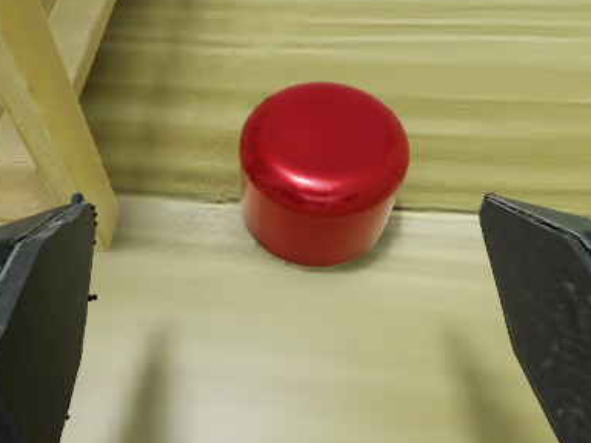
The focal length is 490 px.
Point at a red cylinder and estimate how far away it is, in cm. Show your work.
Pixel: (302, 240)
Edges: (240, 209), (383, 229)
Size in the image = √((383 − 240)² + (229 − 209)²) = 144 px
Real size ≈ 4.6 cm
Distance = focal length × real size ÷ size in the image = 490 × 4.6 ÷ 144 = 15.7 cm
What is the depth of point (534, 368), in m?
0.084
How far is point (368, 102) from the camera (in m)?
0.150
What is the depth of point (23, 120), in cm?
11.9
